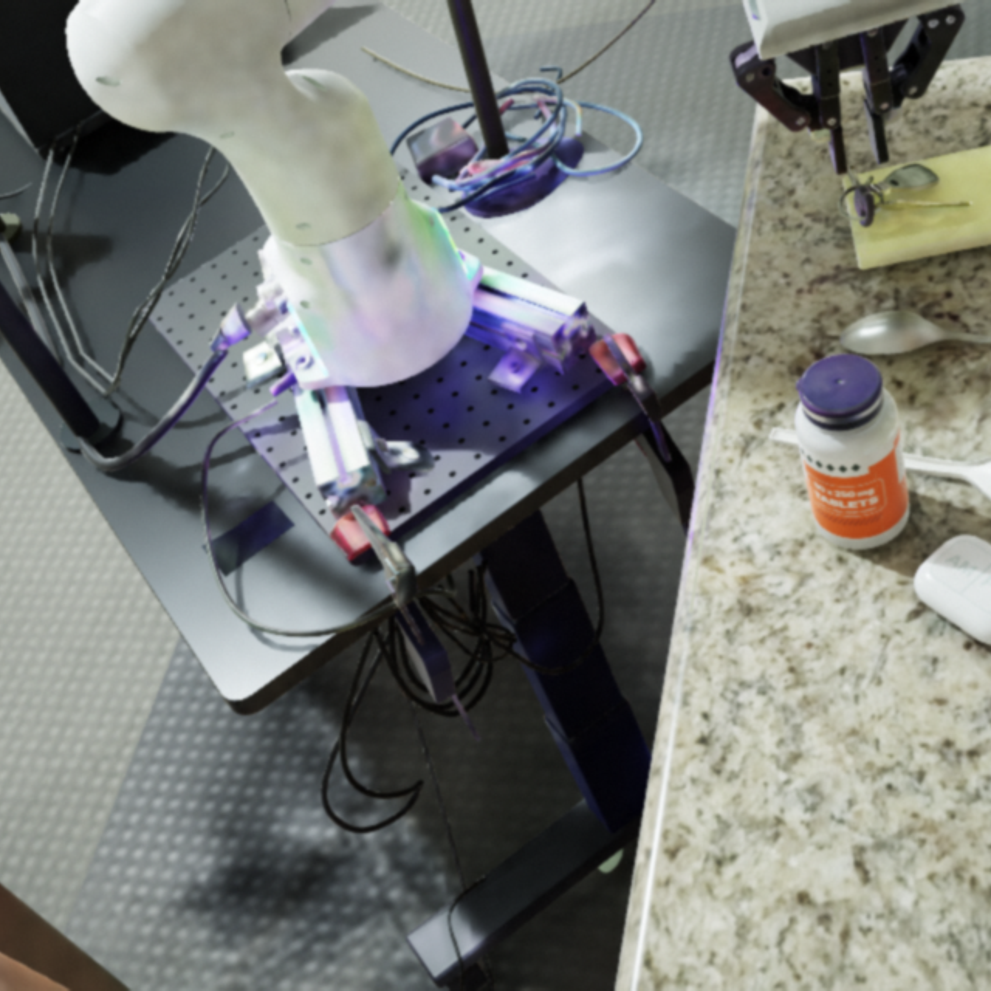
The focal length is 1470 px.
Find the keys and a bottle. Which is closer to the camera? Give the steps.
Keys: at (912, 183), depth ≈ 90.5 cm
Bottle: at (866, 463), depth ≈ 72.6 cm
Depths: 72.6 < 90.5
Closer to the camera: bottle
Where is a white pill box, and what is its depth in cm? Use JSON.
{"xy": [980, 592], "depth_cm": 71.8}
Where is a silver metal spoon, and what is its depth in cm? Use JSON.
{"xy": [909, 338], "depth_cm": 85.0}
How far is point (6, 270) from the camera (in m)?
1.615
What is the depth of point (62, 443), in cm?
138.2
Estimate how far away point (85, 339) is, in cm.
149.0
